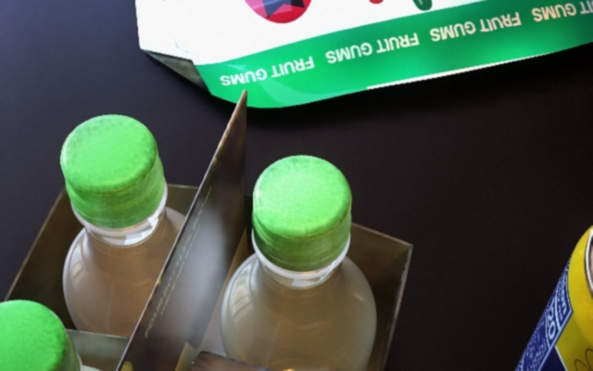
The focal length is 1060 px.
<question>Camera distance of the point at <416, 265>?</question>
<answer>44.2 centimetres</answer>
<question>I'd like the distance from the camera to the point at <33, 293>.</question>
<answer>32.9 centimetres</answer>
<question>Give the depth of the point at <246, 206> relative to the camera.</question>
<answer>33.6 centimetres</answer>
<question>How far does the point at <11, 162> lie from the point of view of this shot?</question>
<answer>46.7 centimetres</answer>
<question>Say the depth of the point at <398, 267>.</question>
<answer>33.5 centimetres</answer>
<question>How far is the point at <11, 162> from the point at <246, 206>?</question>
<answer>17.2 centimetres</answer>
